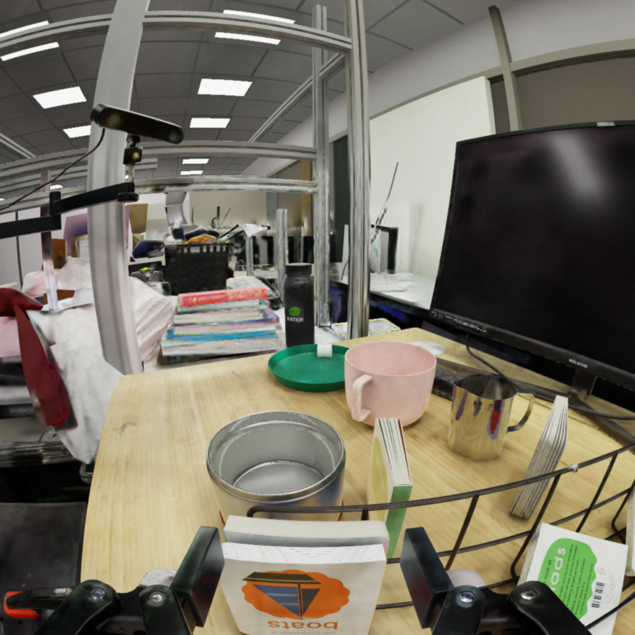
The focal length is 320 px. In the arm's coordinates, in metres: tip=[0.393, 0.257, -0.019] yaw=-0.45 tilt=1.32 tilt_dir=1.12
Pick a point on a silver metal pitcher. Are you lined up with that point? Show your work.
Silver metal pitcher: at (474, 424)
Going straight down, the gripper lands at: (314, 592)
Gap right in the image ≈ 0.180 m
Gap up in the image ≈ 0.191 m
Image right, in the arm's axes = (cos(yaw), sin(yaw)) = (cos(-0.45), sin(-0.45)) = (0.900, -0.435)
Image up, in the arm's axes = (-sin(yaw), cos(yaw)) = (0.435, 0.900)
Move = gap right × image right + gap up × image up = 0.180 × (0.900, -0.435) + 0.191 × (0.435, 0.900) = (0.245, 0.094) m
New position = tip + move = (0.393, 0.257) + (0.245, 0.094) = (0.638, 0.351) m
Distance to move = √(0.245² + 0.094²) = 0.262 m
Lined up (within 0.02 m)? 0.262 ≥ 0.02, so no
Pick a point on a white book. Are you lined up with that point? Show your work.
White book: at (552, 435)
Going straight down, the gripper lands at: (314, 592)
Gap right in the image ≈ 0.200 m
Gap up in the image ≈ 0.088 m
Image right, in the arm's axes = (cos(yaw), sin(yaw)) = (cos(-0.45), sin(-0.45)) = (0.900, -0.435)
Image up, in the arm's axes = (-sin(yaw), cos(yaw)) = (0.435, 0.900)
Move = gap right × image right + gap up × image up = 0.200 × (0.900, -0.435) + 0.088 × (0.435, 0.900) = (0.218, -0.008) m
New position = tip + move = (0.393, 0.257) + (0.218, -0.008) = (0.611, 0.249) m
Distance to move = √(0.218² + (-0.008)²) = 0.218 m
Lined up (within 0.02 m)? 0.218 ≥ 0.02, so no
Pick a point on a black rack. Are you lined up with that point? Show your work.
Black rack: at (528, 533)
Going straight down, the gripper lands at: (314, 592)
Gap right in the image ≈ 0.160 m
Gap up in the image ≈ 0.032 m
Image right, in the arm's axes = (cos(yaw), sin(yaw)) = (cos(-0.45), sin(-0.45)) = (0.900, -0.435)
Image up, in the arm's axes = (-sin(yaw), cos(yaw)) = (0.435, 0.900)
Move = gap right × image right + gap up × image up = 0.160 × (0.900, -0.435) + 0.032 × (0.435, 0.900) = (0.158, -0.041) m
New position = tip + move = (0.393, 0.257) + (0.158, -0.041) = (0.551, 0.216) m
Distance to move = √(0.158² + (-0.041)²) = 0.163 m
Lined up (within 0.02 m)? 0.163 ≥ 0.02, so no
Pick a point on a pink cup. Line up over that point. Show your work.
Pink cup: at (395, 366)
Going straight down, the gripper lands at: (314, 592)
Gap right in the image ≈ 0.125 m
Gap up in the image ≈ 0.366 m
Image right, in the arm's axes = (cos(yaw), sin(yaw)) = (cos(-0.45), sin(-0.45)) = (0.900, -0.435)
Image up, in the arm's axes = (-sin(yaw), cos(yaw)) = (0.435, 0.900)
Move = gap right × image right + gap up × image up = 0.125 × (0.900, -0.435) + 0.366 × (0.435, 0.900) = (0.272, 0.275) m
New position = tip + move = (0.393, 0.257) + (0.272, 0.275) = (0.665, 0.532) m
Distance to move = √(0.272² + 0.275²) = 0.387 m
Lined up to begin with (within 0.02 m)? 0.387 ≥ 0.02, so no
